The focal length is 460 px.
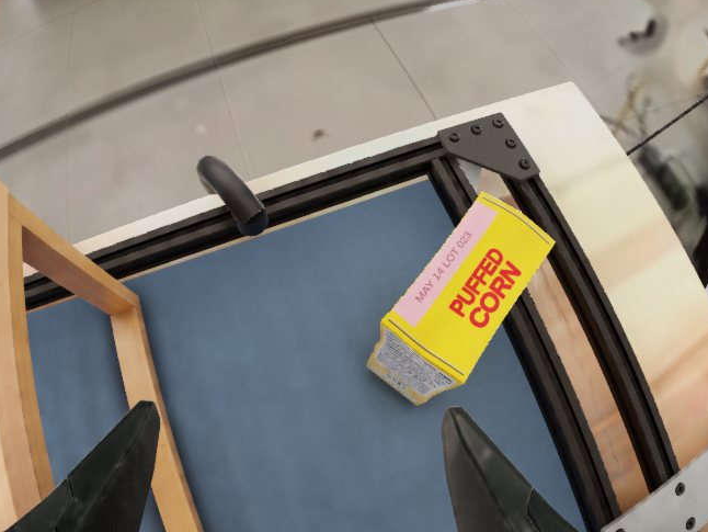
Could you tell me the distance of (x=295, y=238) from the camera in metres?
0.320

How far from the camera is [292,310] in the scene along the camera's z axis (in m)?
0.302

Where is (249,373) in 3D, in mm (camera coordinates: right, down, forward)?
(-67, 71, 286)

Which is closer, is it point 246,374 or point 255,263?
point 246,374

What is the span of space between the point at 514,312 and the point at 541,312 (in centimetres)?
3.7

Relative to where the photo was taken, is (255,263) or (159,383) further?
(255,263)

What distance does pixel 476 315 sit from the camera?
171mm

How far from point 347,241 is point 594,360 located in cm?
19.8

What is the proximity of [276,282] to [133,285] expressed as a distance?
10.8 centimetres

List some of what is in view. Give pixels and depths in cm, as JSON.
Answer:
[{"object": "wooden slatted shelf", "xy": [6, 442], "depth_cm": 11.1}, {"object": "yellow cereal box", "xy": [466, 318], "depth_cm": 17.0}]

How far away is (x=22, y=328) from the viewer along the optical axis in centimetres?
14.5

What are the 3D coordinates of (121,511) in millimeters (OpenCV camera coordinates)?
(-54, 61, 90)

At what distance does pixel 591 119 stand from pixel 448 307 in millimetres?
303

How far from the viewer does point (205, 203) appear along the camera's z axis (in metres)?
0.331

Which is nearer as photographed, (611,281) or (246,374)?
(246,374)

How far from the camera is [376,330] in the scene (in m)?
0.297

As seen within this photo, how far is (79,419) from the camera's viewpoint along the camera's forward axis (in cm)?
26.9

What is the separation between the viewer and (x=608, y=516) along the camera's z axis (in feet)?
0.773
